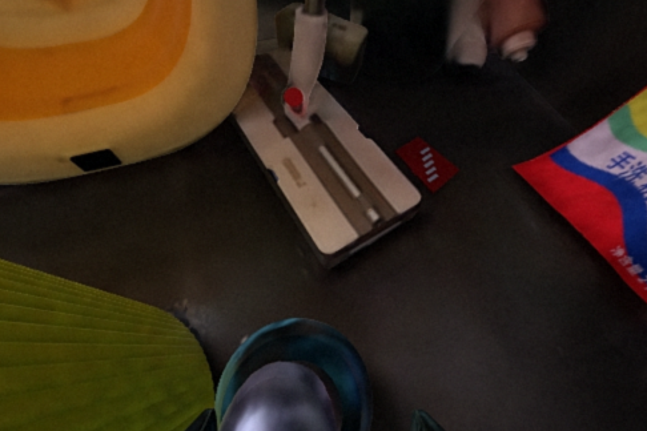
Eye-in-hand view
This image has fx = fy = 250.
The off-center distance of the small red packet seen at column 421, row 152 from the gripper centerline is 174 mm to the right.
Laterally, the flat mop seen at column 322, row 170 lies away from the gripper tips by 19 mm to the right.
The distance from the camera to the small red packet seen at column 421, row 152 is 385 mm.
